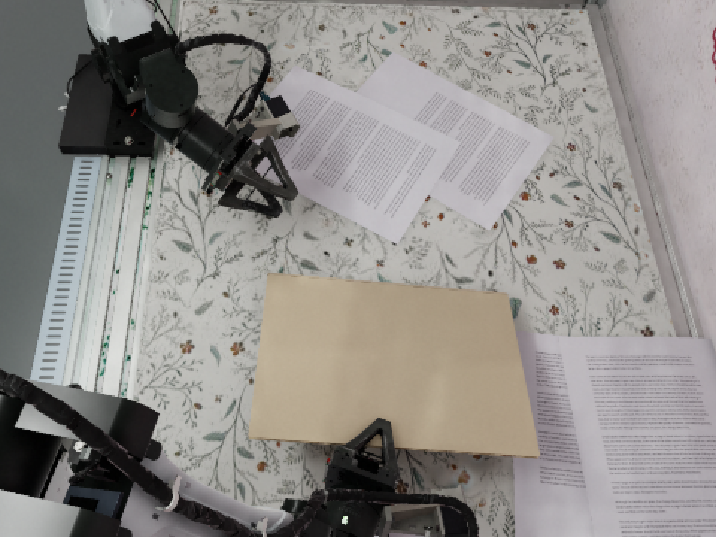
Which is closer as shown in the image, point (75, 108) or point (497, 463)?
point (497, 463)

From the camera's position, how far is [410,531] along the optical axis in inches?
26.25

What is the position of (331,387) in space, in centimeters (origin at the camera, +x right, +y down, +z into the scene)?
(-2.9, 13.2, 77.1)

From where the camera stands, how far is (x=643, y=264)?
98.6 cm

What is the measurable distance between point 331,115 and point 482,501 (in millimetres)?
599

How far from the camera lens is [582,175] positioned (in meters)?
1.053

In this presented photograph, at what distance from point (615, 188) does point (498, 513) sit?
51.7 cm

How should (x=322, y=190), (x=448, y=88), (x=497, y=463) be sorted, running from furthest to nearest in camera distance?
(x=448, y=88) → (x=322, y=190) → (x=497, y=463)

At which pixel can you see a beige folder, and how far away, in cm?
(439, 354), 82.2 cm

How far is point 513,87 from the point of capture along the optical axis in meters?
1.129

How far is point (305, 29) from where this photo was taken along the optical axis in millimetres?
1158

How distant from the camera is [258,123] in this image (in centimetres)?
86.3

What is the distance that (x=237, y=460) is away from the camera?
0.816 metres

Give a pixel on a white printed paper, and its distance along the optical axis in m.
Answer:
(676, 404), 0.886 m

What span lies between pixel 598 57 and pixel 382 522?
2.860 feet

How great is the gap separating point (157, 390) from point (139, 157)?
361 mm

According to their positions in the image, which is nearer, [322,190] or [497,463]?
[497,463]

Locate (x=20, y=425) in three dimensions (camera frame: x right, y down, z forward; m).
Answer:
(-0.197, 0.092, 0.400)

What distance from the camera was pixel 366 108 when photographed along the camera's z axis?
1.082m
